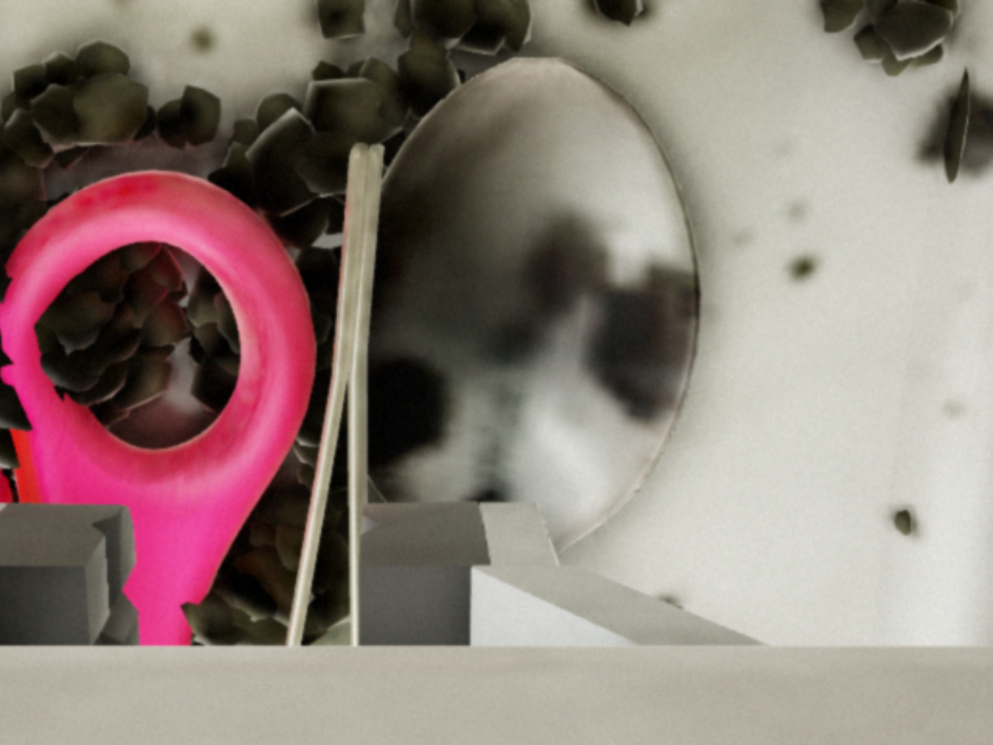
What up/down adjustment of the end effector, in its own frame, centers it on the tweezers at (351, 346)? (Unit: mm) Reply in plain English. The up/down offset of the tweezers at (351, 346) from the tool axis, in gripper coordinates, is 19 mm up.
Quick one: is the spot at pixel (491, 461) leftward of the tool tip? no
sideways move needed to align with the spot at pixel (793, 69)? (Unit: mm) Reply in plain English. Measured sideways from the fingers, the position of the spot at pixel (793, 69) is 50 mm to the right.
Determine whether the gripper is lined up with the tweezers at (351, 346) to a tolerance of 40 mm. yes
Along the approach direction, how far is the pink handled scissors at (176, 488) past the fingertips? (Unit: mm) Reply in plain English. Measured along the approach axis, the fingertips are short of the pink handled scissors at (176, 488) by 15 mm.
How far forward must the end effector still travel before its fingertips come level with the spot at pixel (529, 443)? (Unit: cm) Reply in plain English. For the fingertips to be even with the spot at pixel (529, 443), the arm must advance 2 cm.
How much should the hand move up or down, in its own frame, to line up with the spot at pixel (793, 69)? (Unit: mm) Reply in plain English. The TCP, moving up or down in gripper coordinates to center on the spot at pixel (793, 69), needs to go 43 mm up.
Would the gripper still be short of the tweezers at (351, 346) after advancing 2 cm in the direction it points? no
